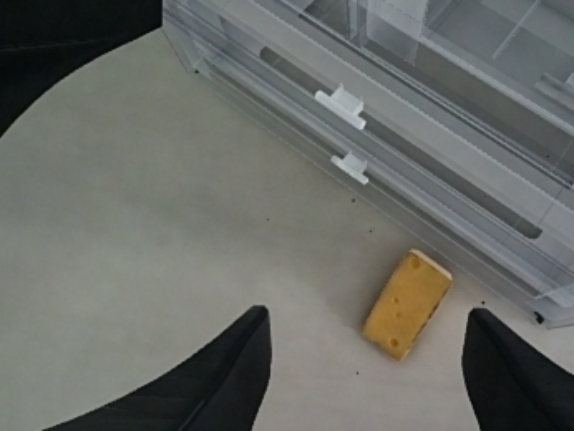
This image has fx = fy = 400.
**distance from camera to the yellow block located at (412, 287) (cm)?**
23.3 cm from the camera.

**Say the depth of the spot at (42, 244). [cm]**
32.5 cm, roughly.

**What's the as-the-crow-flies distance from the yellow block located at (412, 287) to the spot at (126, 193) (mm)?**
Around 221 mm.

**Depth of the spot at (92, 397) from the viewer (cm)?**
Close to 28.0 cm.

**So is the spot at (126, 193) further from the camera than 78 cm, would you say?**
No.

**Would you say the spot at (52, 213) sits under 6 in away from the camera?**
No.

